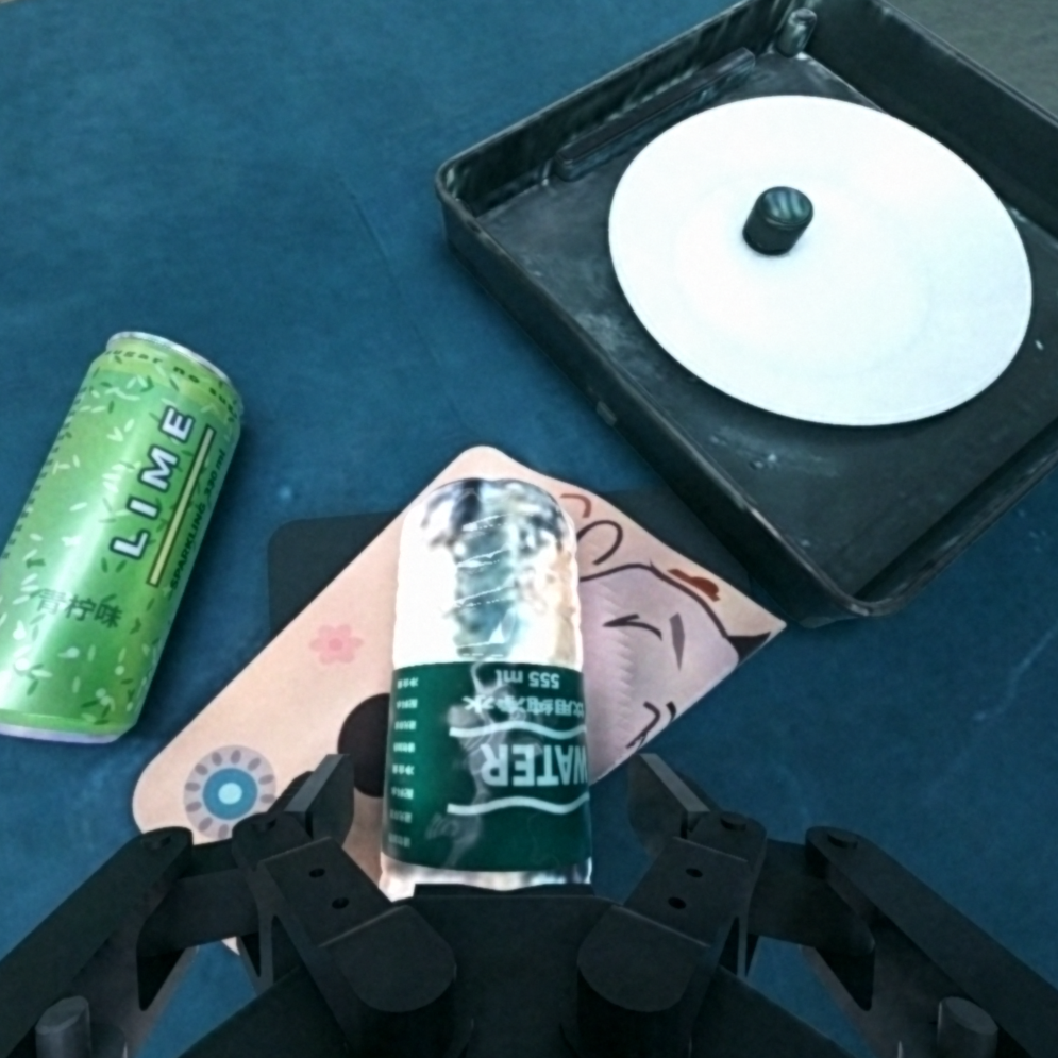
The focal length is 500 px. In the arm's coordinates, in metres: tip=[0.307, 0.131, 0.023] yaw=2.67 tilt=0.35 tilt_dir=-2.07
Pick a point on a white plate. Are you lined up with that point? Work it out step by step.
White plate: at (910, 234)
Spot straight below the gripper: (486, 769)
Error right in the image ≈ 0.228 m
Error up in the image ≈ 0.271 m
Image right, in the arm's axes = (cos(yaw), sin(yaw)) = (cos(2.67), sin(2.67)) = (-0.891, 0.454)
Image up, in the arm's axes = (-sin(yaw), cos(yaw)) = (-0.454, -0.891)
Move = error right × image right + error up × image up = 0.228 × (-0.891, 0.454) + 0.271 × (-0.454, -0.891) = (-0.326, -0.138) m
New position = tip + move = (0.307, 0.131) + (-0.326, -0.138) = (-0.019, -0.007) m
Length of the move = √((-0.326)² + (-0.138)²) = 0.354 m
Lined up (within 0.02 m)? 0.354 ≥ 0.02, so no
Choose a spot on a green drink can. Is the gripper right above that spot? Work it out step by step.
Green drink can: at (69, 555)
Spot straight below the gripper: (486, 769)
Error right in the image ≈ -0.137 m
Error up in the image ≈ 0.068 m
Image right, in the arm's axes = (cos(yaw), sin(yaw)) = (cos(2.67), sin(2.67)) = (-0.891, 0.454)
Image up, in the arm's axes = (-sin(yaw), cos(yaw)) = (-0.454, -0.891)
Move = error right × image right + error up × image up = -0.137 × (-0.891, 0.454) + 0.068 × (-0.454, -0.891) = (0.091, -0.123) m
New position = tip + move = (0.307, 0.131) + (0.091, -0.123) = (0.398, 0.008) m
Length of the move = √(0.091² + (-0.123)²) = 0.153 m
Lined up (within 0.02 m)? 0.153 ≥ 0.02, so no
